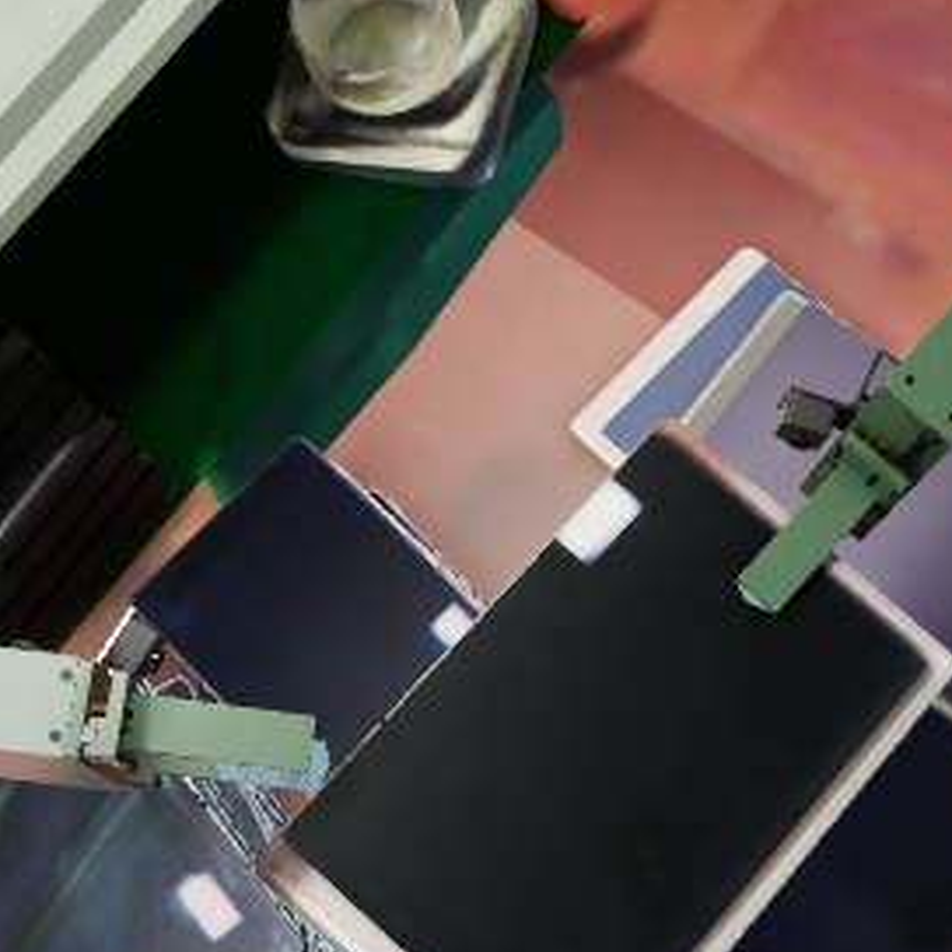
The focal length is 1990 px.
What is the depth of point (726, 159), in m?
1.43
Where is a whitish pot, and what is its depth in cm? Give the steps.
Position in the image: (453, 33)
Endpoints: (287, 37), (520, 87)
Apparent size = √((520 − 287)² + (87 − 37)²) = 238 px
Real size ≈ 17.4 cm
Distance = focal length × real size / apparent size = 1990 × 17.4 / 238 = 145.5 cm
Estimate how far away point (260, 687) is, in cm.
125.0
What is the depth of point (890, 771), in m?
1.95
